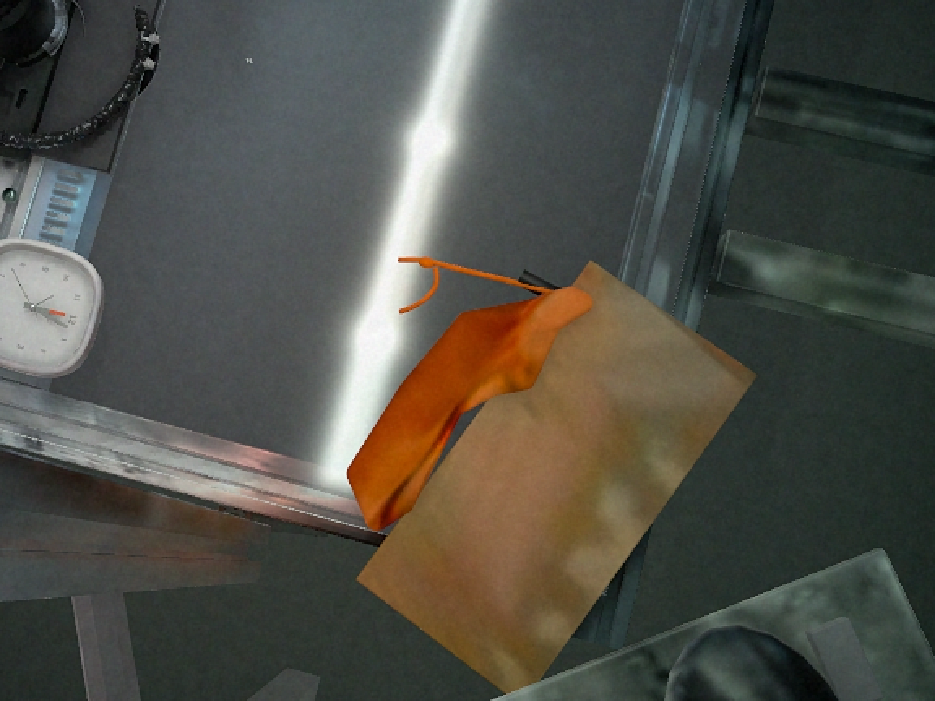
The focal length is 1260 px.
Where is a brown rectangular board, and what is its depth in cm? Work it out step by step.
Location: (533, 511)
Edges: (438, 642), (675, 319)
Span in the image = sqrt((675 - 438)^2 + (642 - 319)^2) = 401 px
True span: about 26.9 cm
Depth = focal length * true span / span in the image = 1260 * 26.9 / 401 = 84.5 cm
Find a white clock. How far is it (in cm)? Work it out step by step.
Location: (13, 289)
Edges: (11, 369), (51, 245)
Span in the image = sqrt((51 - 11)^2 + (369 - 245)^2) = 130 px
True span: about 9.0 cm
Depth = focal length * true span / span in the image = 1260 * 9.0 / 130 = 87.2 cm
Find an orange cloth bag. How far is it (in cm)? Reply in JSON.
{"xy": [517, 357], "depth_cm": 85.1}
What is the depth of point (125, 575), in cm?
47.2
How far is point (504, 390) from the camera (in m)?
0.852
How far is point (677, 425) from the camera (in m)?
0.842
